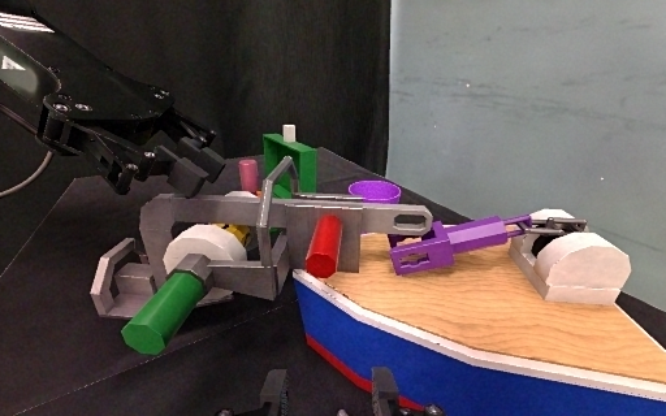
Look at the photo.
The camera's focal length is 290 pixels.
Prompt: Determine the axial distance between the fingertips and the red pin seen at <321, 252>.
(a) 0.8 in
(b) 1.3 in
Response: (a) 0.8 in

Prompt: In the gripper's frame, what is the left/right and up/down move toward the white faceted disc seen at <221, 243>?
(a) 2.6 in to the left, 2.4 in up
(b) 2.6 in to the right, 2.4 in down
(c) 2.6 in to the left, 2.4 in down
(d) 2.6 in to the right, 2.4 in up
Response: (a) 2.6 in to the left, 2.4 in up

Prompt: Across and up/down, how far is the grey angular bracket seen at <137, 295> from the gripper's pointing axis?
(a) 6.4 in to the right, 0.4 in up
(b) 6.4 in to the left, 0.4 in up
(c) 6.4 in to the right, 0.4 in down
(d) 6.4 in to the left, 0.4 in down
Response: (b) 6.4 in to the left, 0.4 in up

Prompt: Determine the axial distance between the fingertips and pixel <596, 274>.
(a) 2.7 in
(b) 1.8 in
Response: (b) 1.8 in

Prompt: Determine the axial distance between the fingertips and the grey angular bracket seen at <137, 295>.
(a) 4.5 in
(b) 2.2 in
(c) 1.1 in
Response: (a) 4.5 in

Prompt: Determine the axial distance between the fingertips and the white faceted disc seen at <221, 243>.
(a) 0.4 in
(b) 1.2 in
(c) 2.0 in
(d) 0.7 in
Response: (c) 2.0 in

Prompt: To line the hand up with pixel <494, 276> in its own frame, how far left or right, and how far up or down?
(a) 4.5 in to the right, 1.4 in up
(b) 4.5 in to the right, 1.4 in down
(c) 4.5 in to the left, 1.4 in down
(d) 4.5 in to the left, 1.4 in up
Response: (a) 4.5 in to the right, 1.4 in up

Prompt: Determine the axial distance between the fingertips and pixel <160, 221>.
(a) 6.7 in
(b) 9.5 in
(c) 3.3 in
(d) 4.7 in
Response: (c) 3.3 in

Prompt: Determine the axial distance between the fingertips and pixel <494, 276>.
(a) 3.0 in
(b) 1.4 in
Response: (a) 3.0 in

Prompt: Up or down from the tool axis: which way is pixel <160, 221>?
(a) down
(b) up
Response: (b) up

